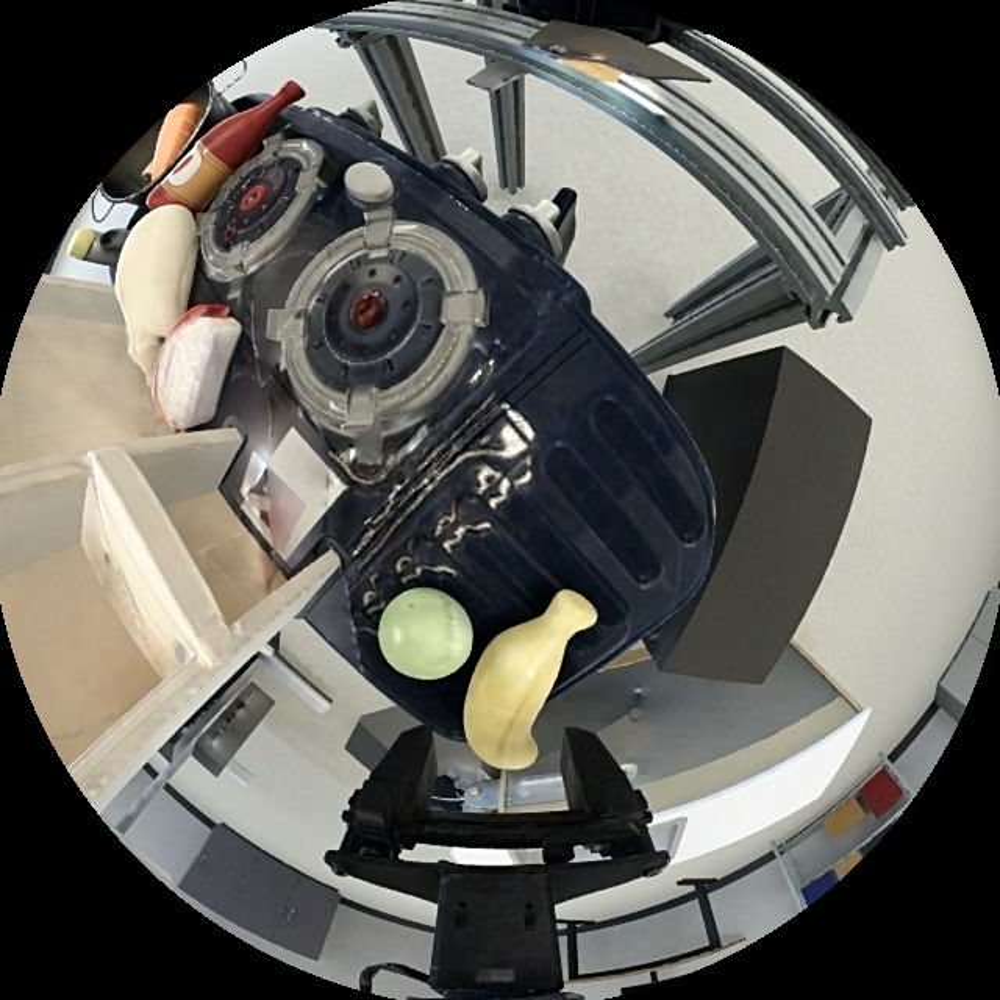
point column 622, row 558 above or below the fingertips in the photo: Above.
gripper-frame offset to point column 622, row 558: Right by 4.7 centimeters, up by 7.7 centimeters, forward by 1.5 centimeters.
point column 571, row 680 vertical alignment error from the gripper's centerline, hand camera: Up by 1.7 centimeters.
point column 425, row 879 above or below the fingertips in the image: Below.
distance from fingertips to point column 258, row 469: 15.6 centimeters.
